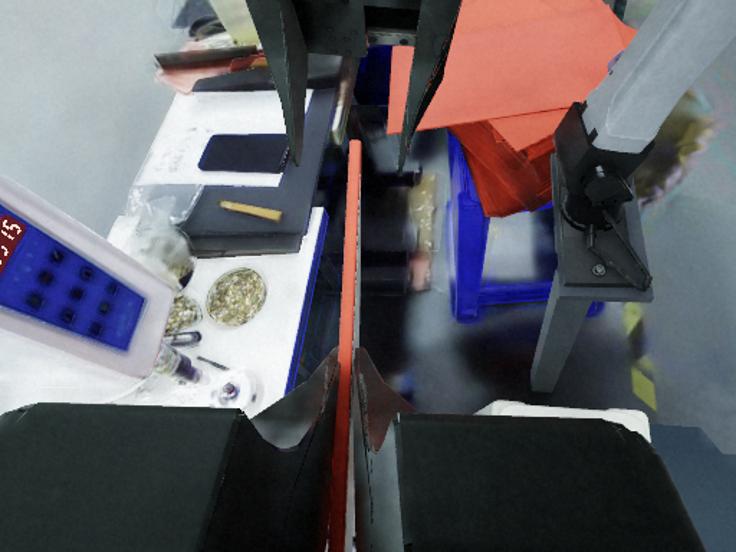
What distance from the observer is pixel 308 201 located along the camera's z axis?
660mm

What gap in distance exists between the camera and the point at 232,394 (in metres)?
0.518

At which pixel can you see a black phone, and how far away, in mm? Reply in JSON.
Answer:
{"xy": [240, 153], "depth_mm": 741}

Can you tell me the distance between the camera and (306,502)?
0.073 meters

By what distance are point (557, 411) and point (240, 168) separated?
2.206ft

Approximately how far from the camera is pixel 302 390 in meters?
0.098

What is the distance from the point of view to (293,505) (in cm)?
6.0

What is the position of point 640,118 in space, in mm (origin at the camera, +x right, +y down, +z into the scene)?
(243, -140, 385)

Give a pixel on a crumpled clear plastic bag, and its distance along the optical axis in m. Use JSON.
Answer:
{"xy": [155, 213], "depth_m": 0.709}

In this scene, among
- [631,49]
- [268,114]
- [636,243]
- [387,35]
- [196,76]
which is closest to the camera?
[387,35]

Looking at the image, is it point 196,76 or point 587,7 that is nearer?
point 587,7

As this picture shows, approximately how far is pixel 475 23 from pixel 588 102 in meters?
0.476

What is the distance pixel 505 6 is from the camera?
0.798 meters

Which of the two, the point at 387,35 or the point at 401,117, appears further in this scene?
the point at 401,117

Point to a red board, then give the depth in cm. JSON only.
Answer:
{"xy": [341, 479], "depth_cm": 11.3}

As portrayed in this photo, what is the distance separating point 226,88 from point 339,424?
0.854 meters

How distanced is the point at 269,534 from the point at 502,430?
1.16 inches

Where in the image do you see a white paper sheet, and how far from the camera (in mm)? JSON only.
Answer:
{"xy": [259, 114], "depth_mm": 795}

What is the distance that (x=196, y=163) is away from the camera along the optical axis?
770mm

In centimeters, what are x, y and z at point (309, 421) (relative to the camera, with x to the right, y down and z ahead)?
(-1.1, 2.7, 8.0)

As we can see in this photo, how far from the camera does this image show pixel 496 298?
1.217 meters
